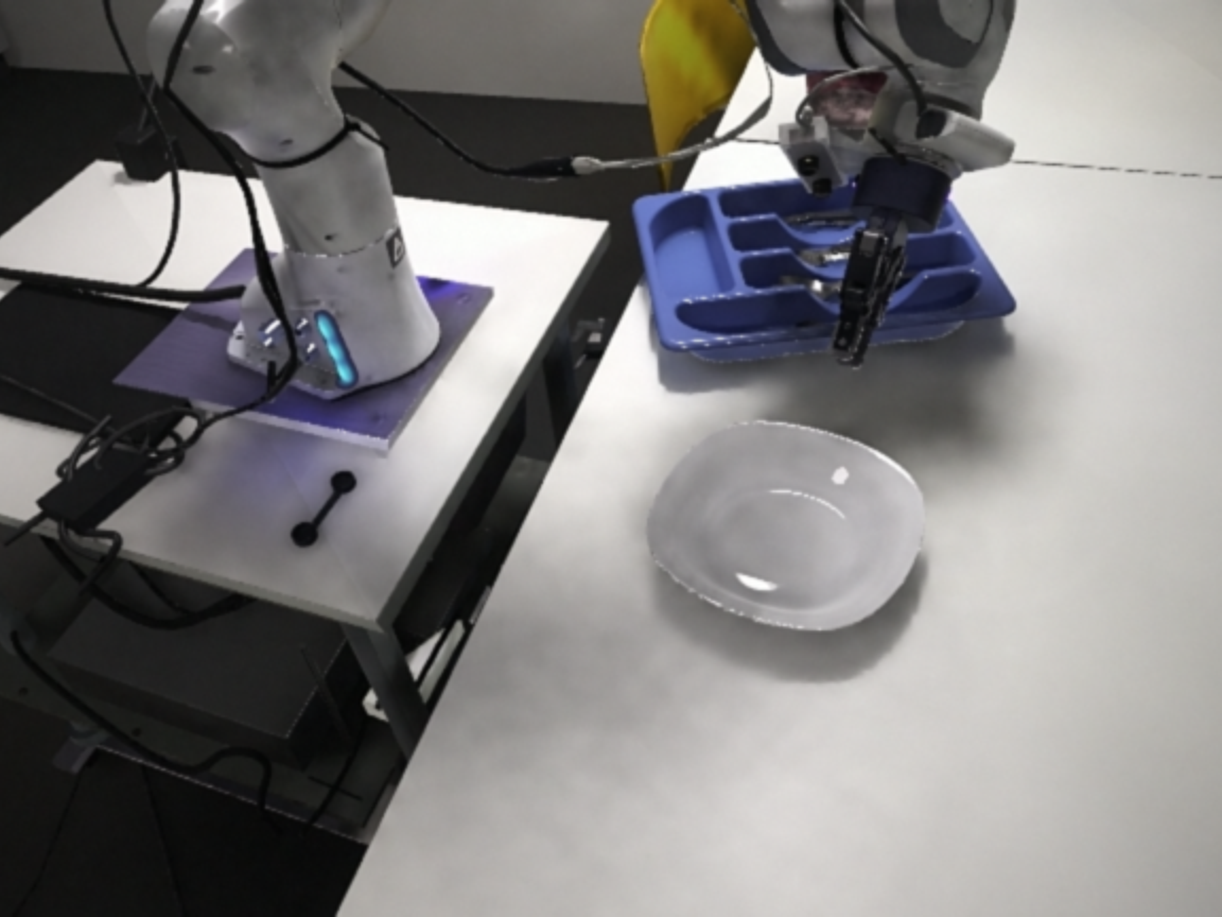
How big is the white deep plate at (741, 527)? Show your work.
Physical size ≈ 21.0 cm
Opposite edges: (666, 479), (909, 570)
Size in pixels = √((909 − 666)² + (570 − 479)²) = 259 px
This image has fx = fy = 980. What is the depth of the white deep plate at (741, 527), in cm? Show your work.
Distance from the camera = focal length × physical size ÷ size in pixels = 980 × 21.0 ÷ 259 = 79.5 cm
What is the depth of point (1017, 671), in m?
0.73
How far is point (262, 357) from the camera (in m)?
1.00
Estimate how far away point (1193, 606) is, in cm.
75.0
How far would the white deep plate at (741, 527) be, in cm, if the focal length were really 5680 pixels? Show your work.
Distance from the camera = focal length × physical size ÷ size in pixels = 5680 × 21.0 ÷ 259 = 460.5 cm
